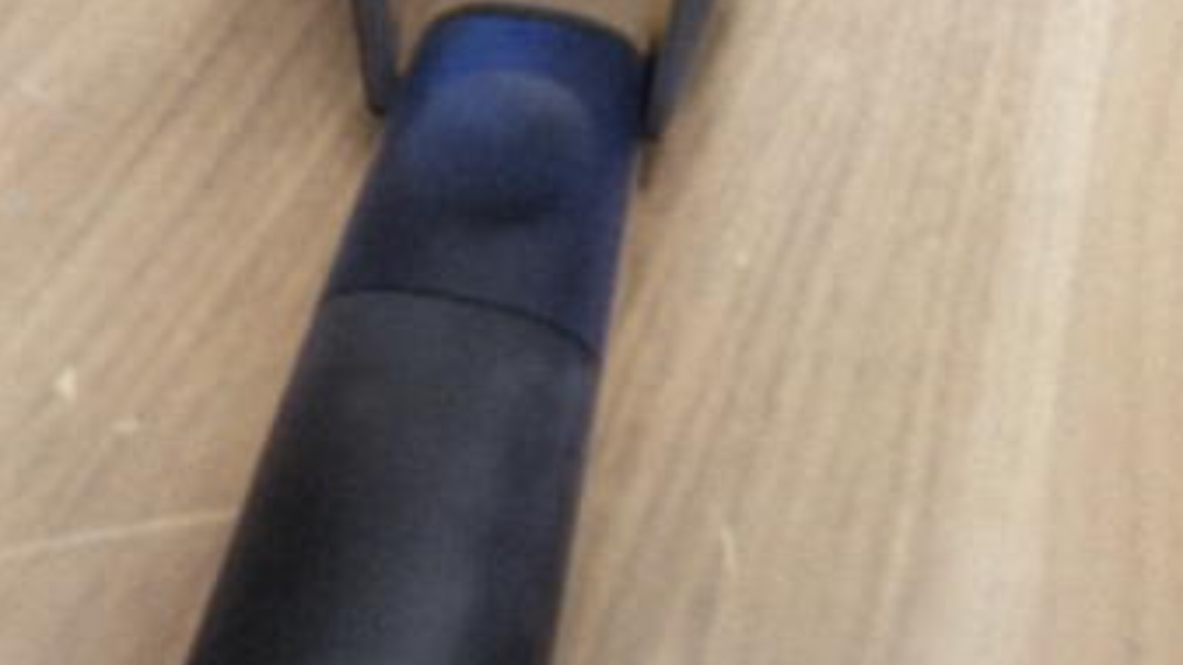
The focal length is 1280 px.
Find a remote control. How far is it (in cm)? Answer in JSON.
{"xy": [533, 148], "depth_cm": 19.2}
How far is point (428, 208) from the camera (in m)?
0.180
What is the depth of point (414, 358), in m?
0.161
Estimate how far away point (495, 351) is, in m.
0.163
